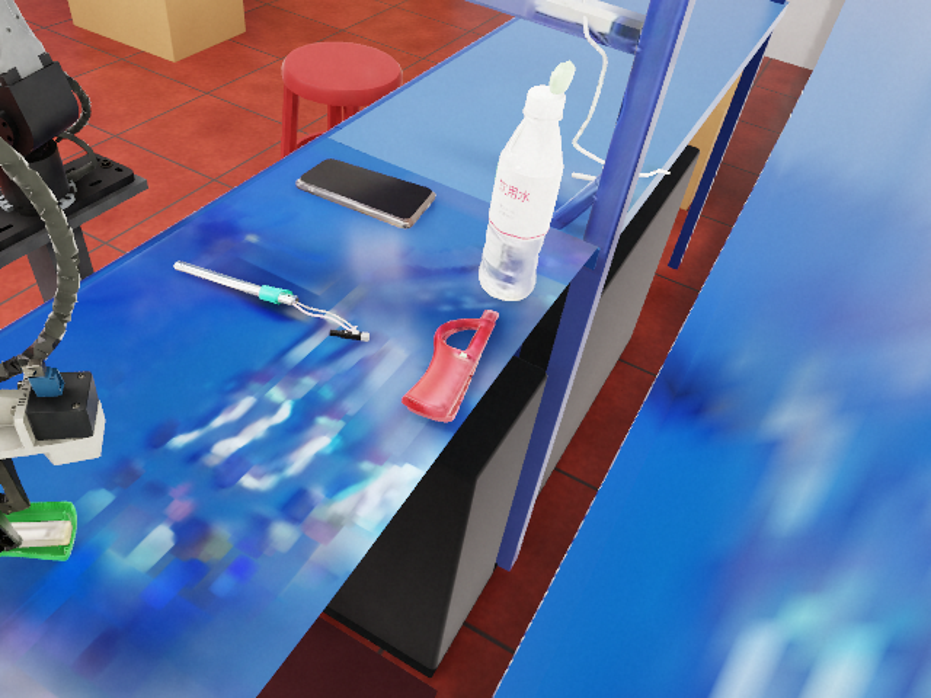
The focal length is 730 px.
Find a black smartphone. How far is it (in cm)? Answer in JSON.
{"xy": [409, 201], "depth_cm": 85.5}
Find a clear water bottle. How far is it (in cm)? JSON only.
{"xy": [518, 166], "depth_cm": 65.8}
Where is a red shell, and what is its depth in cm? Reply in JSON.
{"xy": [435, 394], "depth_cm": 62.7}
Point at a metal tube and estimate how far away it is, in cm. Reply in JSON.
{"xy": [272, 295], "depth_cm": 70.9}
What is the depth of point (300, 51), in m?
1.841
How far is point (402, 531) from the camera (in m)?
0.982
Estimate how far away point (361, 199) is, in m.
0.845
